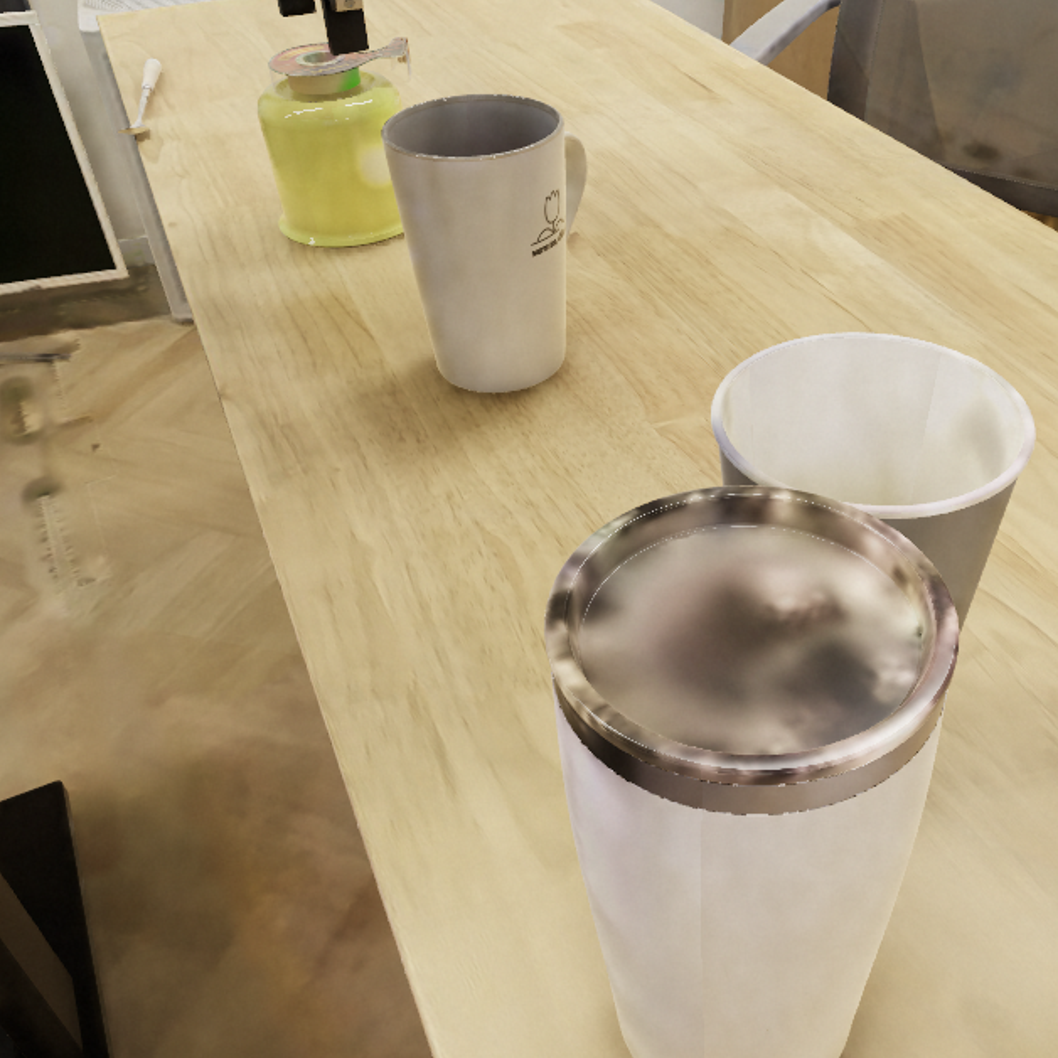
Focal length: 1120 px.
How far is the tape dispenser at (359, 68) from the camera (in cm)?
66.4
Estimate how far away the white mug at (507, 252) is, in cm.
54.7
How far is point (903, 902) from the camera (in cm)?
35.3
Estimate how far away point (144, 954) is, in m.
1.077
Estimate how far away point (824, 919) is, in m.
0.231
